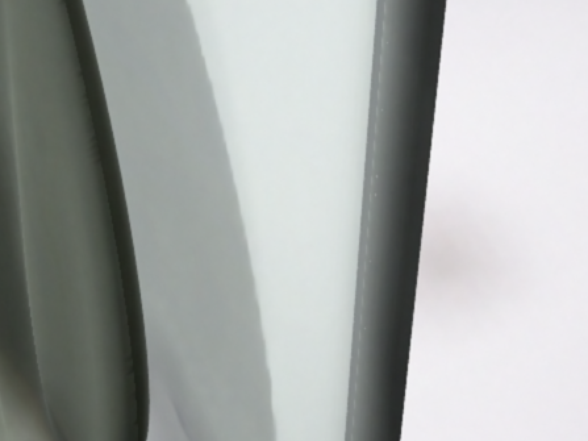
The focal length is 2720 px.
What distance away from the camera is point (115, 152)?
0.547 meters

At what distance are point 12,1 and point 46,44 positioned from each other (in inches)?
0.65

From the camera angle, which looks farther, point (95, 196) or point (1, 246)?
point (1, 246)

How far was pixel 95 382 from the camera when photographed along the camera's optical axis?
57.6cm

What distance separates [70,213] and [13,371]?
0.343 ft

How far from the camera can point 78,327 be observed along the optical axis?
575mm

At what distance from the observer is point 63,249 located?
564mm

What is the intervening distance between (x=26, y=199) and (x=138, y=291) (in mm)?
32

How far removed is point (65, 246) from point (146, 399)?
0.128 ft

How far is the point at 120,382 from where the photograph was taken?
0.562 metres

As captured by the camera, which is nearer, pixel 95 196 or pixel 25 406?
pixel 95 196

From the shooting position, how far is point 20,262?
610mm

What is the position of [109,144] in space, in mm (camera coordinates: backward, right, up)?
(-544, -37, 15)

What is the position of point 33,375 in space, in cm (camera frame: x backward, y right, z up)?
(-63.8, -6.1, -3.6)

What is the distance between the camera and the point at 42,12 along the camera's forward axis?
53.2 centimetres

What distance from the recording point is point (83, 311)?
0.567 meters

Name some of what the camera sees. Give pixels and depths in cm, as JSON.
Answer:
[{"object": "hand towel", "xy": [32, 267], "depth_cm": 58.3}]
